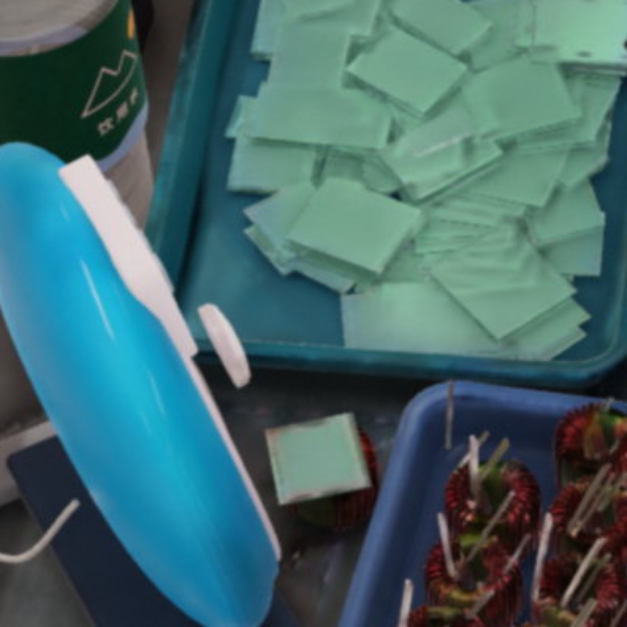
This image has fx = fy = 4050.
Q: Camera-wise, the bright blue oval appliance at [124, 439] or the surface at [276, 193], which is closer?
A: Of the bright blue oval appliance at [124, 439] and the surface at [276, 193], the one in front from the camera's view is the bright blue oval appliance at [124, 439].
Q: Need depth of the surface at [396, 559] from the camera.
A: The depth of the surface at [396, 559] is 1.91 m.
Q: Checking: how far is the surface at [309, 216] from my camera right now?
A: In camera coordinates, the surface at [309, 216] has a depth of 2.04 m.
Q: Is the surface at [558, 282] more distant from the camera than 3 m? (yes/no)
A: No
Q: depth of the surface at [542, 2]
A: From the viewpoint of this photo, the surface at [542, 2] is 2.11 m away.
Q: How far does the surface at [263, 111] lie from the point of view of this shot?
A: The surface at [263, 111] sits 2.09 m from the camera.
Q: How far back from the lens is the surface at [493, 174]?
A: The range from the camera to the surface at [493, 174] is 2.05 m.
